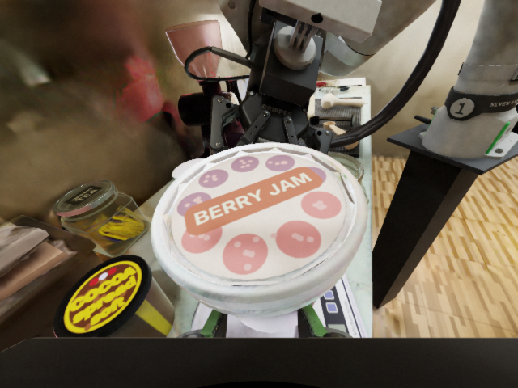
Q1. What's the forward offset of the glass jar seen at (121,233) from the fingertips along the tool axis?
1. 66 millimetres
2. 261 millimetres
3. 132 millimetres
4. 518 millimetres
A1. 2

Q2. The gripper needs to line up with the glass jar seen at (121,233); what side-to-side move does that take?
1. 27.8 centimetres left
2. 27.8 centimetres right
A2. 1

